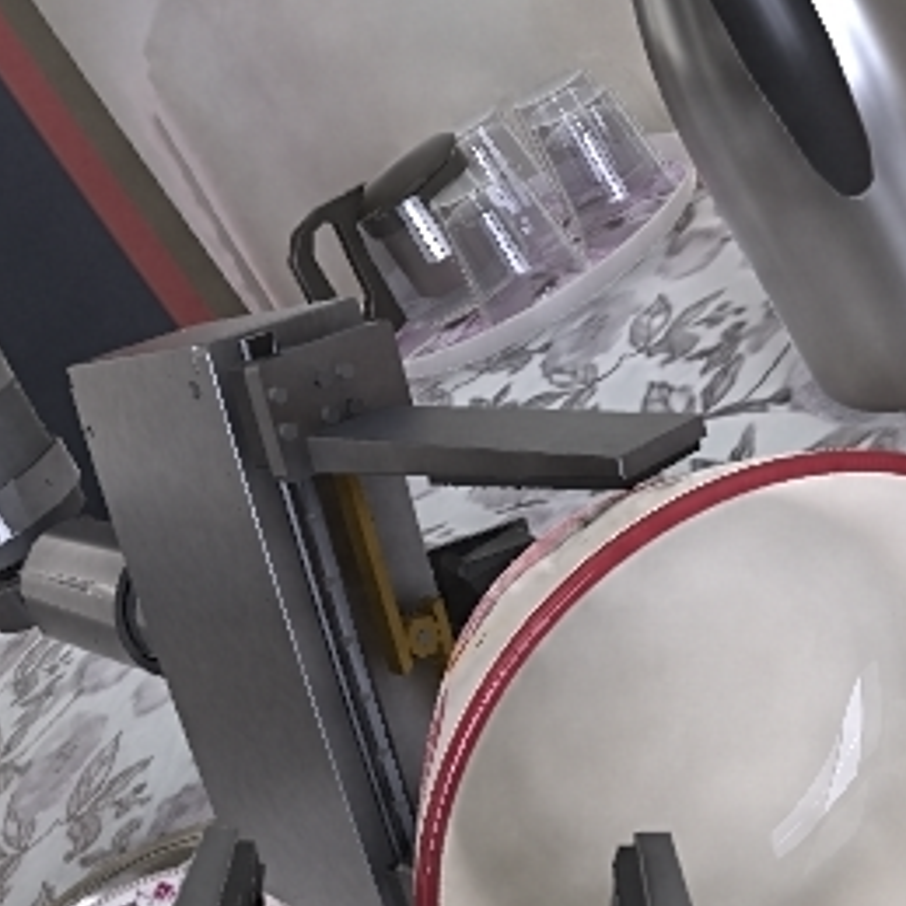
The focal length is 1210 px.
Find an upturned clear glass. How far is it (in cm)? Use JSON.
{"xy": [470, 211], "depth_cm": 71.8}
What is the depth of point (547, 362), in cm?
69.6
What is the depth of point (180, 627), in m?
0.32
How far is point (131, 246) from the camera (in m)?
1.01
